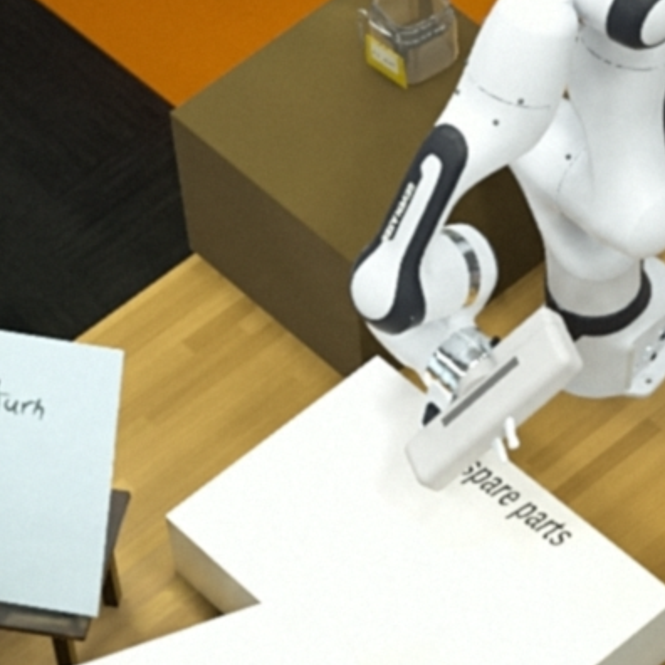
The range from the camera to the spot at pixel (146,103) is 6.09 m.
The camera is separated from the dark brown wooden stand at pixel (27,620) by 4.41 m.
Seen from the camera, the clear plastic jar at pixel (398,51) lies at a depth of 4.71 m.
The spot at pixel (600,412) sits 4.76 m from the camera.
The scene depth at the spot at pixel (375,445) is 4.62 m.
Seen from the camera, the spot at pixel (91,259) lies at a depth of 5.91 m.
The z-distance from the camera to the spot at pixel (482,571) is 4.50 m.
